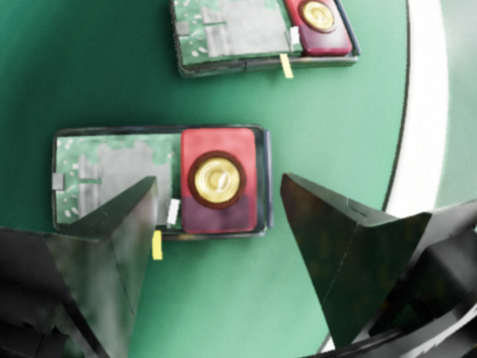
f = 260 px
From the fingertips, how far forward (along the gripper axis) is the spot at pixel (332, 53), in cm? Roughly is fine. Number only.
4
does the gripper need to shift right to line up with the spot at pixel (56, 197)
No
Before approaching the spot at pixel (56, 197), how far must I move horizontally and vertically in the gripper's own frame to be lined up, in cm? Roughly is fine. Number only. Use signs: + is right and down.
[-8, 1]
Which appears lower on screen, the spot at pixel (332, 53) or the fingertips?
The fingertips
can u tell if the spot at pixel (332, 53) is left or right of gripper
right
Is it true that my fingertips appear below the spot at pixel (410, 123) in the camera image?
Yes
